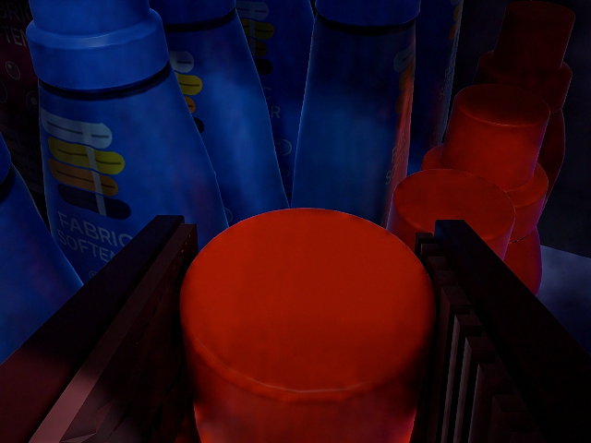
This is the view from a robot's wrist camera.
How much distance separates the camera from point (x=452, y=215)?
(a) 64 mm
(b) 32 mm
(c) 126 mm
(c) 126 mm

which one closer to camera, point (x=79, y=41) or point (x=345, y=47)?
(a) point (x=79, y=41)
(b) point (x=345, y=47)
(a) point (x=79, y=41)

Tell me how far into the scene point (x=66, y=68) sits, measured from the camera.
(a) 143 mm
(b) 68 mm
(a) 143 mm

